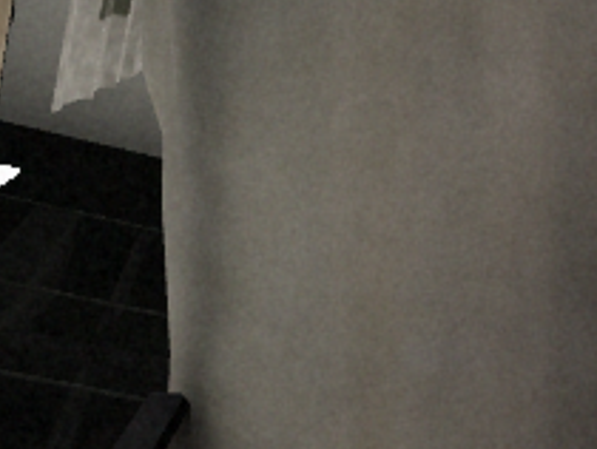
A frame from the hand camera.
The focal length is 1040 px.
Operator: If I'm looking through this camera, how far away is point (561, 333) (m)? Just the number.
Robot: 0.120
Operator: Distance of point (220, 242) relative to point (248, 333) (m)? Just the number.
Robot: 0.013
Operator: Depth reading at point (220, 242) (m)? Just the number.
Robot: 0.133
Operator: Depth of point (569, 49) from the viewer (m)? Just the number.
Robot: 0.115
